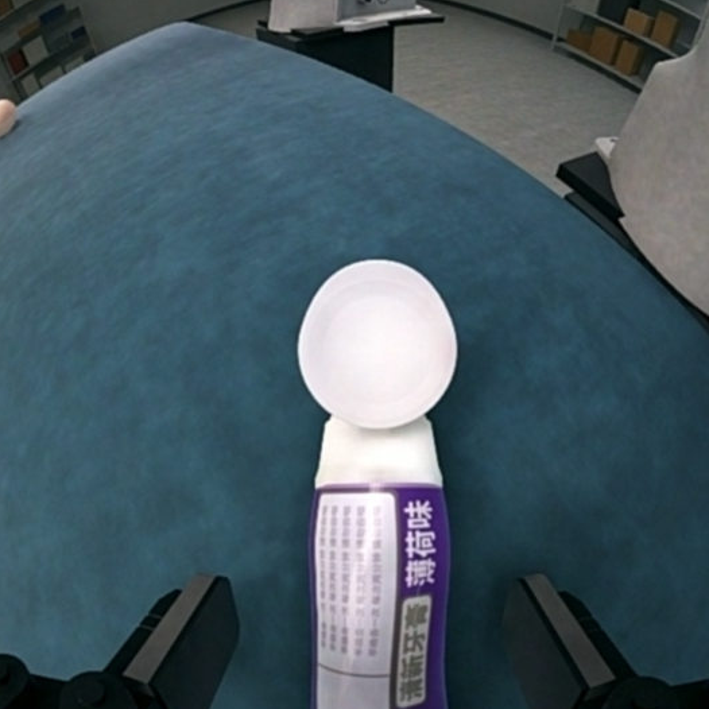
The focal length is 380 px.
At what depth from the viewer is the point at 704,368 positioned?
4.84 inches

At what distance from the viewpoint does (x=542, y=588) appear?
0.063 meters

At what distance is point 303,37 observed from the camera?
325mm

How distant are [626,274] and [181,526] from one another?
0.216 meters

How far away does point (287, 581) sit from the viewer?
0.332ft

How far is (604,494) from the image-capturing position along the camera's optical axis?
10.6 centimetres

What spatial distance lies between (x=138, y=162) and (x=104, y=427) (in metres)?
0.193

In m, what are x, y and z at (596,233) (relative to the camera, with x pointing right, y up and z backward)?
(0.124, 0.062, -0.161)

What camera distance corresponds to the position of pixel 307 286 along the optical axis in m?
0.151

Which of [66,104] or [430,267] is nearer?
[430,267]

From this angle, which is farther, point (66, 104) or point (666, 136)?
point (66, 104)

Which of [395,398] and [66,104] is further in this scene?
[66,104]

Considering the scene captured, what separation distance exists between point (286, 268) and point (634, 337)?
6.05 inches

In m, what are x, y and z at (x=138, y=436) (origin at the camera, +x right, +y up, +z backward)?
(-0.081, -0.030, -0.125)

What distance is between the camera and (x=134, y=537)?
4.22 inches

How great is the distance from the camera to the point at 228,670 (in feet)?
0.284

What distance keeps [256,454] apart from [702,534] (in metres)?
0.173
